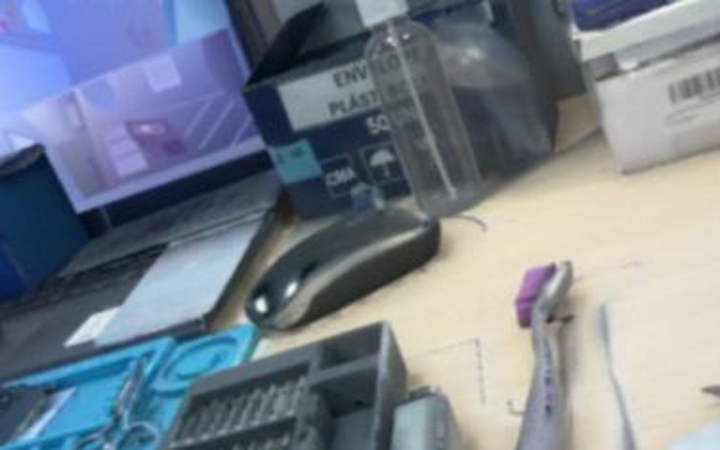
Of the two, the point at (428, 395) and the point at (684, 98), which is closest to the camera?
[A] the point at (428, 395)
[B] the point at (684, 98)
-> A
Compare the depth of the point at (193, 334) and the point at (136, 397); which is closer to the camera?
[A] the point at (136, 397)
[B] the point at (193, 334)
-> A
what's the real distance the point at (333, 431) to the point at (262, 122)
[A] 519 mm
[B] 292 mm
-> B
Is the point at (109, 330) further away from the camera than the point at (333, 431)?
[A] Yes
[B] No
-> A
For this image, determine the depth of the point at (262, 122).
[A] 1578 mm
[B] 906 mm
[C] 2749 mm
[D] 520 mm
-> D
